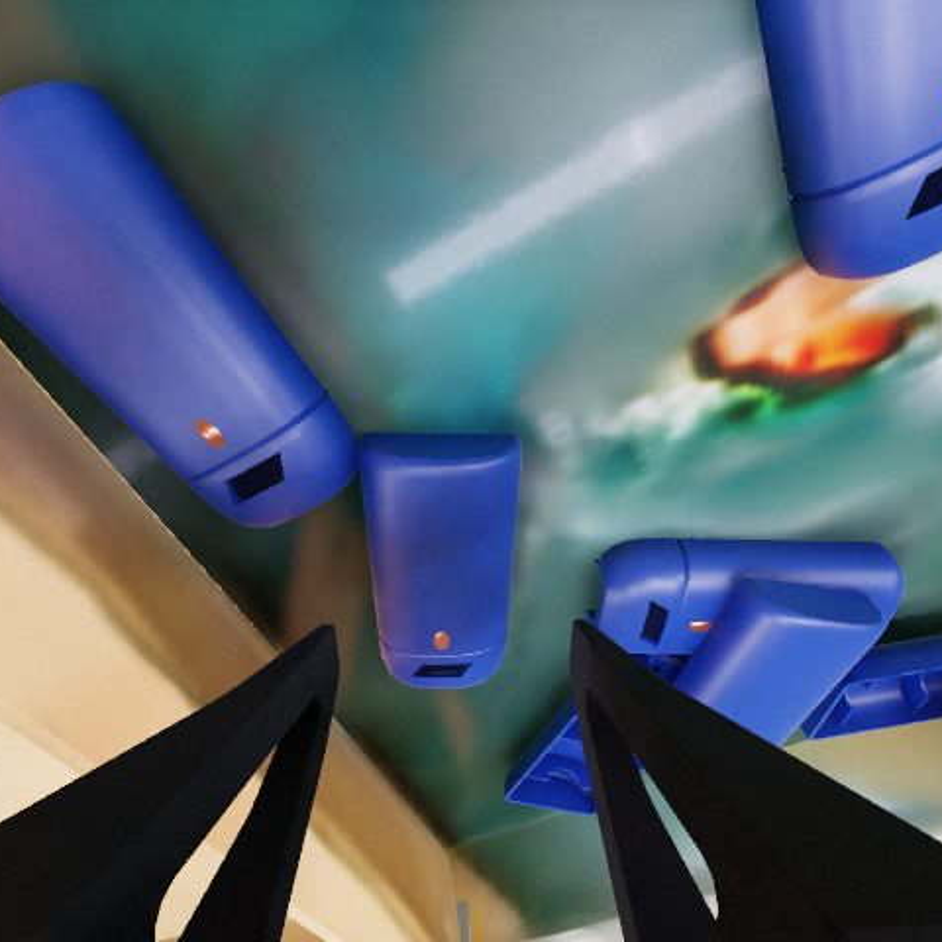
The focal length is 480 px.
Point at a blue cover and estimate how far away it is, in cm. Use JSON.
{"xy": [452, 542], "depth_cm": 12.6}
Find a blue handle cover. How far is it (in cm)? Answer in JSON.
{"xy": [676, 575], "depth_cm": 14.0}
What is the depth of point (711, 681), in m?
0.145
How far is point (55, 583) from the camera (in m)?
0.095
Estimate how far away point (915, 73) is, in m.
0.080
